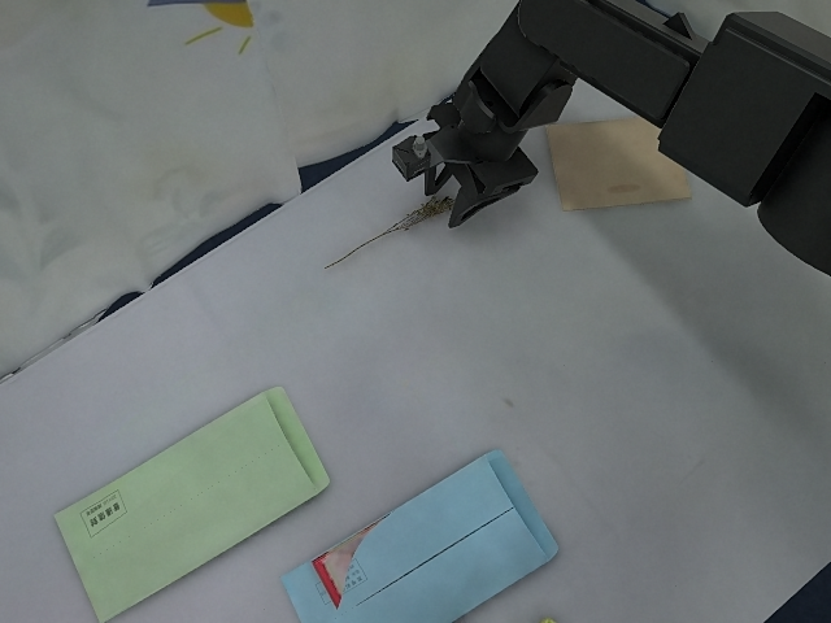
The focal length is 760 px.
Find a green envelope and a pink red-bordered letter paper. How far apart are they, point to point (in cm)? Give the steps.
Green envelope: at (279, 470), depth ~ 69.9 cm
Pink red-bordered letter paper: at (329, 573), depth ~ 67.9 cm
Difference across the image ~ 10.0 cm
Depth difference = 69.9 - 67.9 = 2.0 cm
Total distance = sqrt(difference across the image**2 + depth difference**2) = sqrt(10.0**2 + 2.0**2) = 10.2 cm
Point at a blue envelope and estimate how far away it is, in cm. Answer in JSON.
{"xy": [466, 508], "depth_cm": 68.6}
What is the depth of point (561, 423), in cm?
73.1
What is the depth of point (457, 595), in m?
0.661
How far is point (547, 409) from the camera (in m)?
0.736
